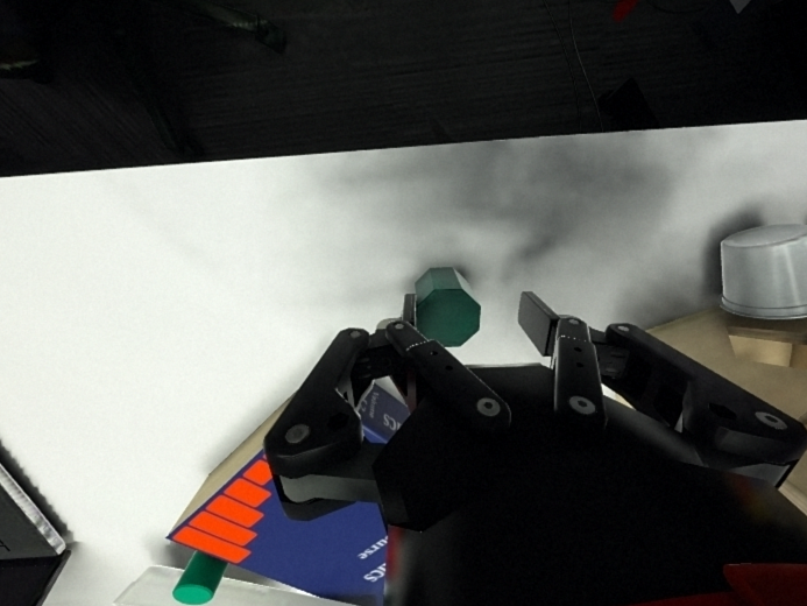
Relative to the gripper's fingertips, the spot at pixel (158, 448) is positioned 10.0 inches to the left, 5.6 inches down and 0.5 inches forward.
Relative to the gripper's fingertips, the spot at pixel (32, 359) is positioned 12.1 inches to the left, 1.9 inches down and 0.4 inches forward.
Relative to the gripper's fingertips, the spot at pixel (73, 195) is positioned 9.0 inches to the left, 2.5 inches up and 0.5 inches forward.
